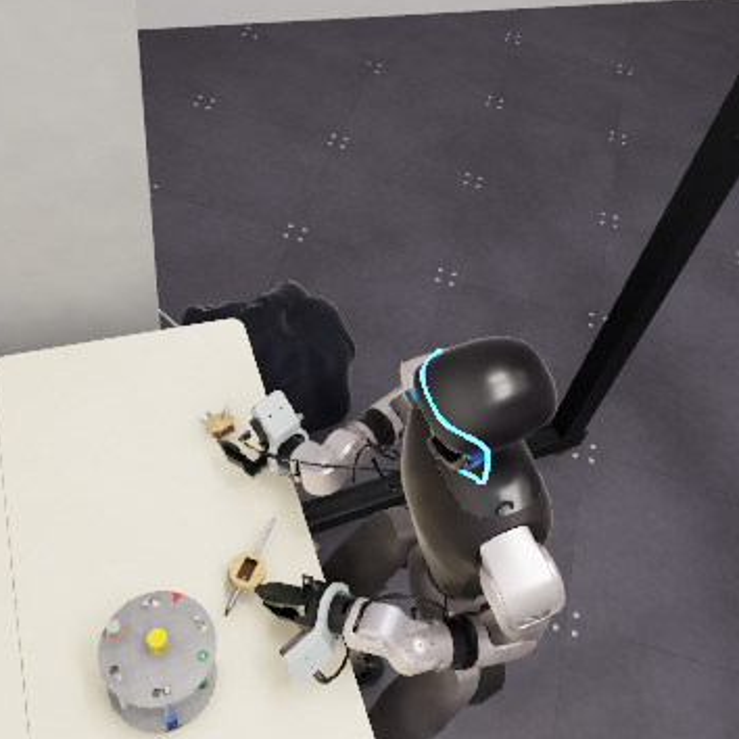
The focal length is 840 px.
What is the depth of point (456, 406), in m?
0.80
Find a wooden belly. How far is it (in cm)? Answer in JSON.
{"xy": [247, 564], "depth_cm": 115.8}
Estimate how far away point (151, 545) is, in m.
1.18
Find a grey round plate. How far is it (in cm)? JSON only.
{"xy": [151, 666], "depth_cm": 96.7}
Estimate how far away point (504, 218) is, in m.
2.89
